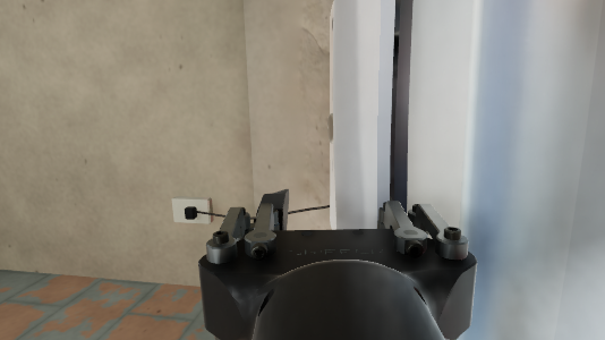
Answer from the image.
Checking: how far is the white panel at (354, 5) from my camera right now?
Approximately 0.169 m.
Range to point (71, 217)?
I'd estimate 1.135 m.
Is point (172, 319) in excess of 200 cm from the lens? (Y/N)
N
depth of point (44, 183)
Close to 1.126 m.
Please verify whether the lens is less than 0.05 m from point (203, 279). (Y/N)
N
